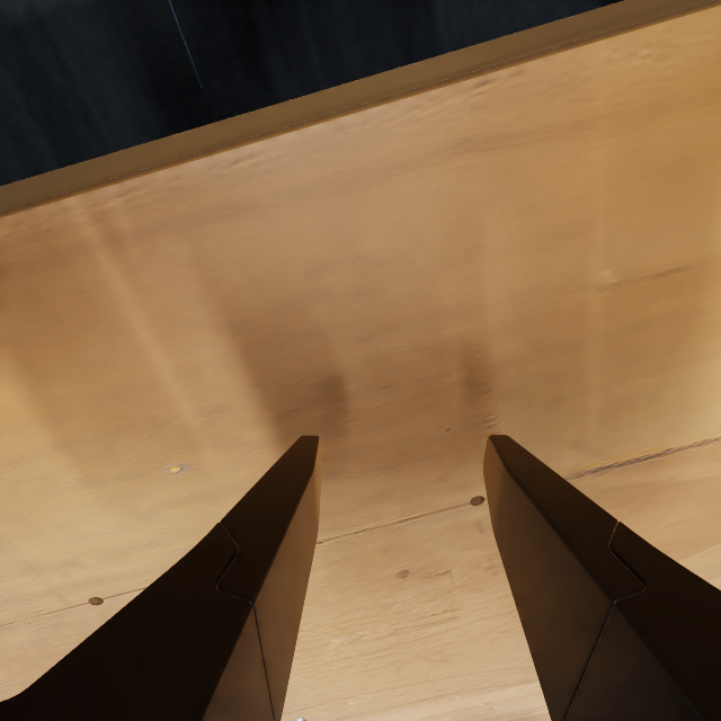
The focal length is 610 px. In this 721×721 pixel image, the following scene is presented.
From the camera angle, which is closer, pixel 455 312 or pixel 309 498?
pixel 309 498

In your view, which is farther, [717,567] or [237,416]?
[717,567]

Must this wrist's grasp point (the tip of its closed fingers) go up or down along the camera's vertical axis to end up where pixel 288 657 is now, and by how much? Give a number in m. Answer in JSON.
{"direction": "down", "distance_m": 0.031}

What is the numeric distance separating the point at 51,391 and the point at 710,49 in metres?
0.19

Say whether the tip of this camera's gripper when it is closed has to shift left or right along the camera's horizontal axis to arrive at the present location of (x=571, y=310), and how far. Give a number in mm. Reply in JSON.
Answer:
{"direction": "right", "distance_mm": 52}

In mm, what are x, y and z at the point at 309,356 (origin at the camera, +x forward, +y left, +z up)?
(174, 15, 1)

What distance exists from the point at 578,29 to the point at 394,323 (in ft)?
0.28

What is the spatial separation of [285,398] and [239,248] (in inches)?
1.97

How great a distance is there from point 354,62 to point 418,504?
86.4cm

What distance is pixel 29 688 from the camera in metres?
0.06

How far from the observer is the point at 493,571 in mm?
250

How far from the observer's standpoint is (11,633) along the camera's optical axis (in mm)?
234

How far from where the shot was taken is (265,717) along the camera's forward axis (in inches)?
3.42

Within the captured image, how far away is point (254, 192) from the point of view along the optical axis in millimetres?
144

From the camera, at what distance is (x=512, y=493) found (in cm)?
10.9

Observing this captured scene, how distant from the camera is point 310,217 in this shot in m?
0.15

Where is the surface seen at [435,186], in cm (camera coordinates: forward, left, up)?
(14.9, -1.8, 4.2)

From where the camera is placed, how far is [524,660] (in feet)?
0.98

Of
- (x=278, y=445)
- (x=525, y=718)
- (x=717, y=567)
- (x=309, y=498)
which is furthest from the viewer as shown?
(x=525, y=718)

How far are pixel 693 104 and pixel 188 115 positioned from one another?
918 millimetres

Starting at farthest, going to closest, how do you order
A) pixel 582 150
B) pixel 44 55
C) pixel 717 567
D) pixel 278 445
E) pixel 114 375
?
pixel 44 55 > pixel 717 567 > pixel 278 445 > pixel 114 375 > pixel 582 150

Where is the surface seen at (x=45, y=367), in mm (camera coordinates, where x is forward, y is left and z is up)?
(166, 85, -2)

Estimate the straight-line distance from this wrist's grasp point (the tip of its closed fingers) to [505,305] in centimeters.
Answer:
6.4

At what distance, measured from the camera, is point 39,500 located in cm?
19.4

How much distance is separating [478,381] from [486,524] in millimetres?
71

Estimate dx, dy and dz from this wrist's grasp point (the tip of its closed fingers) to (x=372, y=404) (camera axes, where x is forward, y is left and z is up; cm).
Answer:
(5.9, 0.5, 0.4)

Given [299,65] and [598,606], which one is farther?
[299,65]
